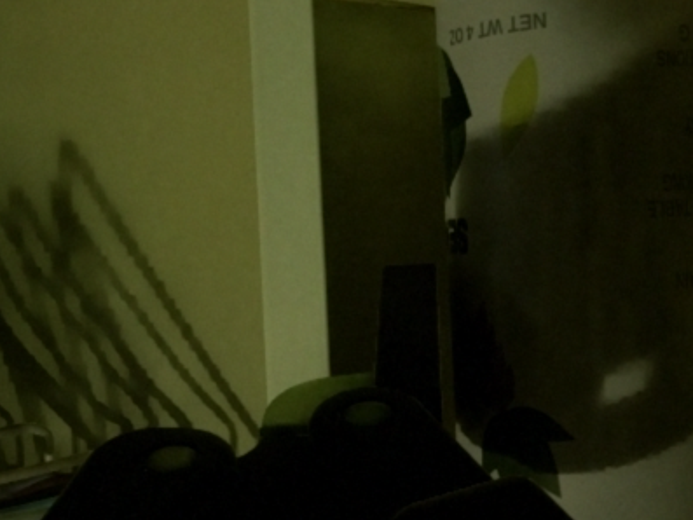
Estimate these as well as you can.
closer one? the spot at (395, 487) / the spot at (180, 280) The spot at (395, 487).
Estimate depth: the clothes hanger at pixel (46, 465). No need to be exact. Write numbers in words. Eighty centimetres.
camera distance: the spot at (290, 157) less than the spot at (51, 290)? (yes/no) Yes.
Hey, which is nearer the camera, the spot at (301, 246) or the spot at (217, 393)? The spot at (301, 246).
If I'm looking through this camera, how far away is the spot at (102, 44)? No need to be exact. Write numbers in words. Eighty-eight centimetres.
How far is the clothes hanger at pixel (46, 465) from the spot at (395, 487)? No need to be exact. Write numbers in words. Seventy-three centimetres.
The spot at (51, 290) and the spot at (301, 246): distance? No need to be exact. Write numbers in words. Seventy-eight centimetres.
